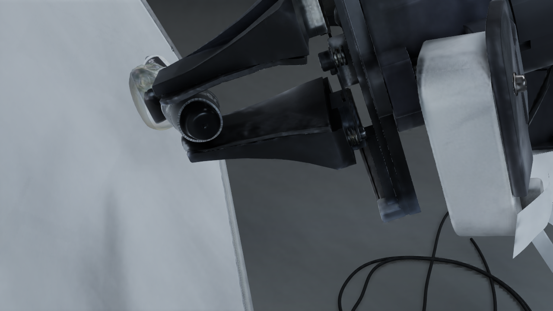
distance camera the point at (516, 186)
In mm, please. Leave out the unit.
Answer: 198
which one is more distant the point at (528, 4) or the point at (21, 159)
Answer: point at (21, 159)
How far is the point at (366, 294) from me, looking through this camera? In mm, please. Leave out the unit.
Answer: 1637
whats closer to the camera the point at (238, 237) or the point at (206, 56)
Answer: point at (206, 56)
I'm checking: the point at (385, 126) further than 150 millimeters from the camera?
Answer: Yep.
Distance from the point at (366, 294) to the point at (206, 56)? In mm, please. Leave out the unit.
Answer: 1447
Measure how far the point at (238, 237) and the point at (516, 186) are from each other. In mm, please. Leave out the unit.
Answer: 477
